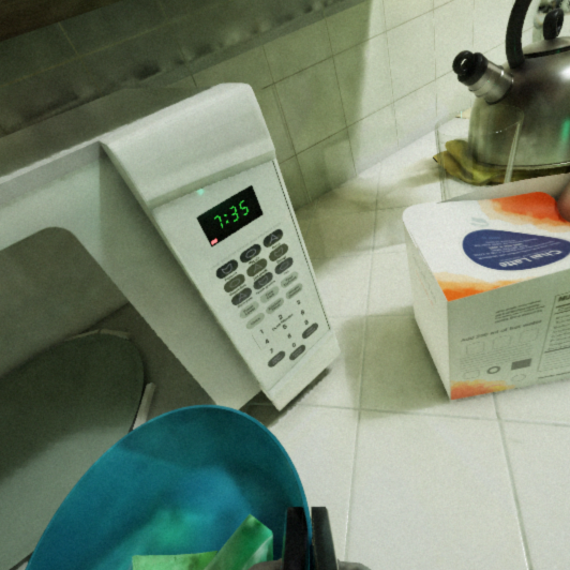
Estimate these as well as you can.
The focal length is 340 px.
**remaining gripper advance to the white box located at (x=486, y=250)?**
9.3 centimetres.

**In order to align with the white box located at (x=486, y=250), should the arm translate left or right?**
Right.

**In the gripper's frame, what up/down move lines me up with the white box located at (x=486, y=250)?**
Up by 13.2 centimetres.

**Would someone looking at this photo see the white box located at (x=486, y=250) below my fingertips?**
No.

